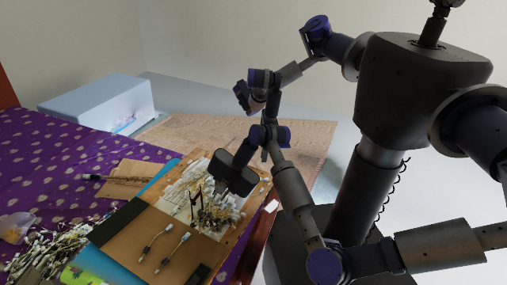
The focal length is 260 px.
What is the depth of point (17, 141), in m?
1.641
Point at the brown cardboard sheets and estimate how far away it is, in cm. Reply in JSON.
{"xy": [142, 165], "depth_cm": 154.1}
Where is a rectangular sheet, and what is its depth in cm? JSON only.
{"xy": [171, 202], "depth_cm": 95.0}
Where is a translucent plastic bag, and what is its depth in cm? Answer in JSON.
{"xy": [16, 219], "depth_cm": 117.1}
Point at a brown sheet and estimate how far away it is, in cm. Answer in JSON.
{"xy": [125, 239], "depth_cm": 81.4}
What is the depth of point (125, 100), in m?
2.382
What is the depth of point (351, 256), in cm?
55.3
